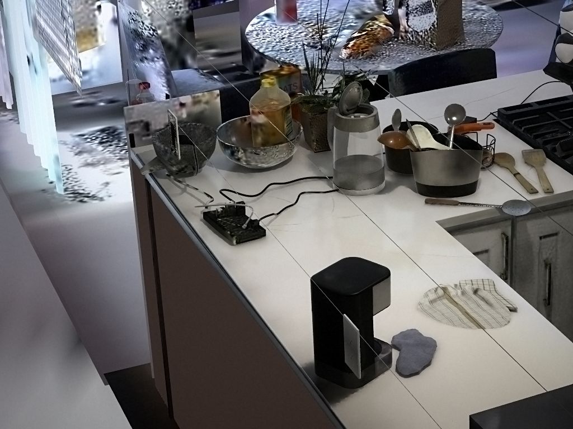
Give the depth of the glass kettle at (352, 169) relative to the camera. (Unit: m) -> 4.43 m.
From this vantage point, how far off is the point at (548, 326), in m? -> 3.72 m.
Which of the potted plant at (308, 102) and the blue grey cloth at (411, 362) is at the front, depth-wise? -> The blue grey cloth.
Compare the depth of the point at (245, 137) and the checked dish towel at (452, 313); which is closer to the camera? -> The checked dish towel at (452, 313).
What's the camera's distance to the power strip at (238, 229), in m? -> 4.24 m.
Say the depth of the brown ladle at (387, 141). (Unit: m) -> 4.30 m.
Which is at a greater distance from the camera, the point at (300, 97) or the point at (397, 339)? -> The point at (300, 97).
What depth would a depth sensor at the camera report for the point at (182, 140), in m? -> 4.32 m.
